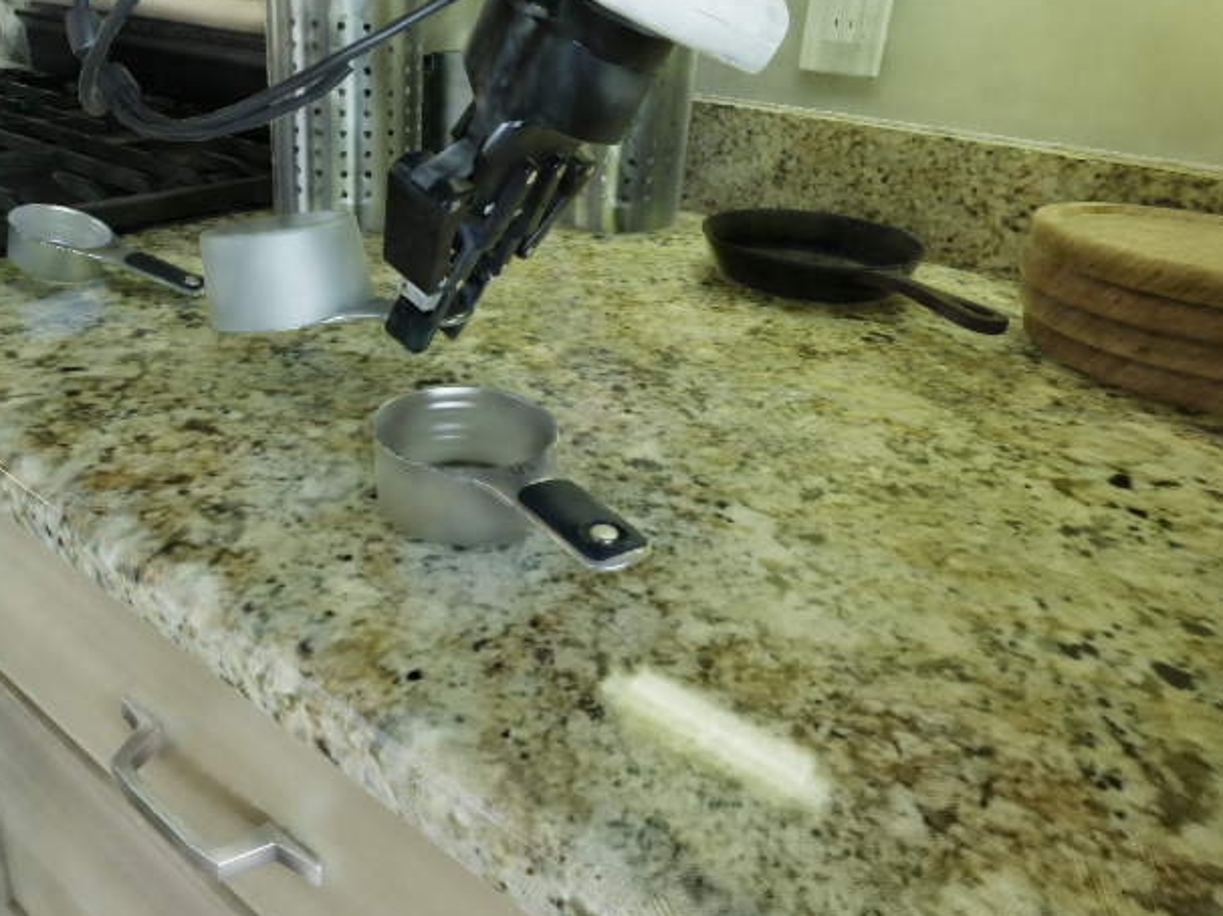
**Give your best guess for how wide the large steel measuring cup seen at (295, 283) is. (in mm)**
80

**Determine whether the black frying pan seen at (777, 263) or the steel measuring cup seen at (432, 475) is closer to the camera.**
steel measuring cup

